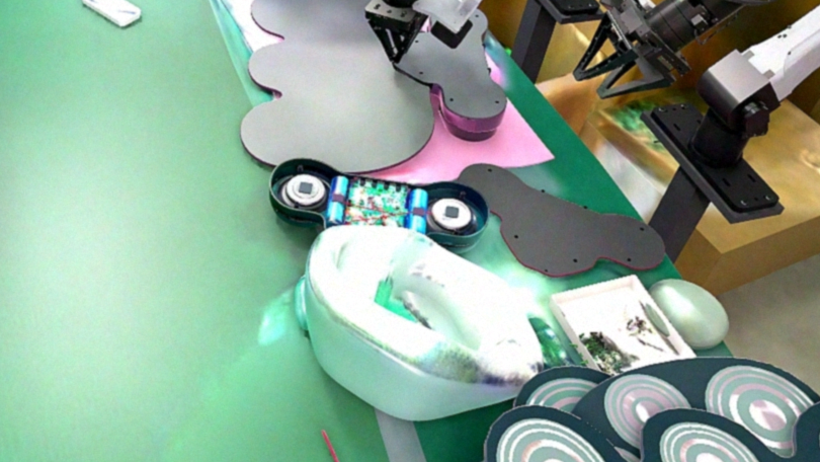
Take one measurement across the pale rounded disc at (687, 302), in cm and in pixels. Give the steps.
Physical span ≈ 9.0 cm
Endpoints: (670, 278), (718, 343)
Apparent span = sqrt((718 - 670)^2 + (343 - 278)^2) = 81 px
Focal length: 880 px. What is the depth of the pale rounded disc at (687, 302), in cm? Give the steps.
Depth = focal length * physical span / apparent span = 880 * 9.0 / 81 = 97.8 cm
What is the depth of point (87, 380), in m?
0.888
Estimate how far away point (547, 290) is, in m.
1.025
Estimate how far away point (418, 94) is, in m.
1.206
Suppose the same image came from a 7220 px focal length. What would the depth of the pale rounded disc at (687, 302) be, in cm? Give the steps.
Depth = focal length * physical span / apparent span = 7220 * 9.0 / 81 = 802.2 cm
